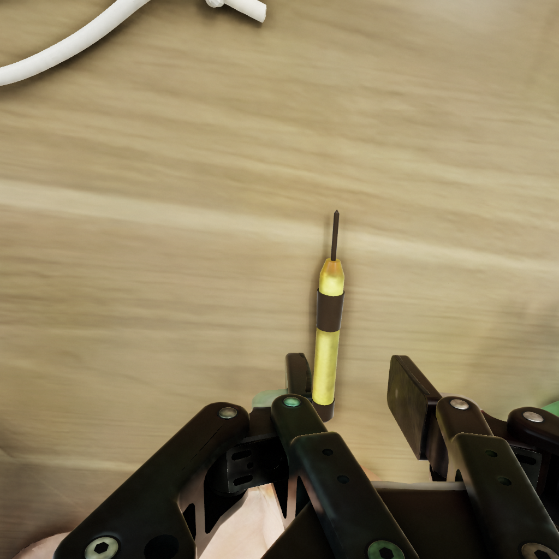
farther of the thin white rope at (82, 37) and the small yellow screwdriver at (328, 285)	The small yellow screwdriver.
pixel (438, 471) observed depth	12.7 centimeters.
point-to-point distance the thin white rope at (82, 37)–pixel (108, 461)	22.6 centimeters.
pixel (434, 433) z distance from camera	12.9 centimeters.
